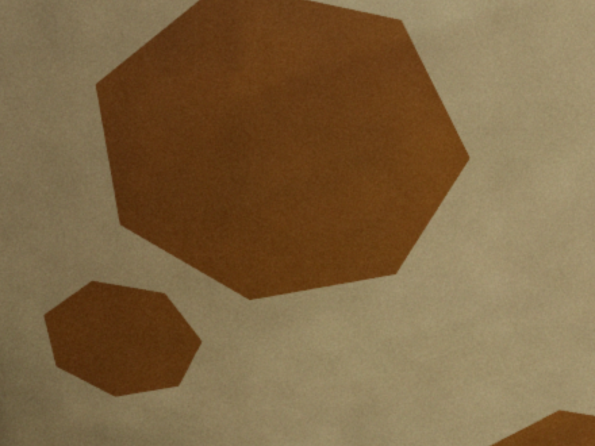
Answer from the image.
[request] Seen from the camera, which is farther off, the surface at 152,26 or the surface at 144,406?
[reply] The surface at 144,406
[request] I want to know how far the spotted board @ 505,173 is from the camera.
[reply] 7.1 cm
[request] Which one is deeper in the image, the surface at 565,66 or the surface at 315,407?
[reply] The surface at 315,407
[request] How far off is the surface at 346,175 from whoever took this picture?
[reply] 7.2 cm
